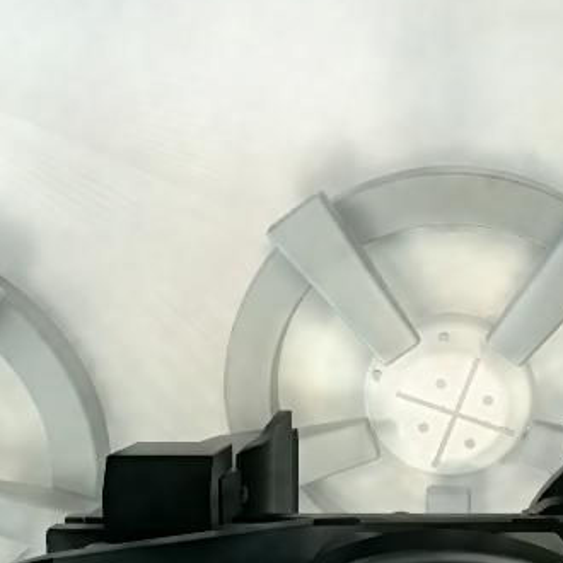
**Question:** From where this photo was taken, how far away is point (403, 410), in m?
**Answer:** 0.264 metres.

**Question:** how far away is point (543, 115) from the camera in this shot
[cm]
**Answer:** 25.2 centimetres.

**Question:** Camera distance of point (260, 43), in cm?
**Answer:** 26.0 centimetres.

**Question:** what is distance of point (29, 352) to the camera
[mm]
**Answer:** 282 millimetres.

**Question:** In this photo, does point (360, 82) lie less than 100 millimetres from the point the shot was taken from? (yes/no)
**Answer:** No.

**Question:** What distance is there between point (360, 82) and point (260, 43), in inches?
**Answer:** 1.1 inches.

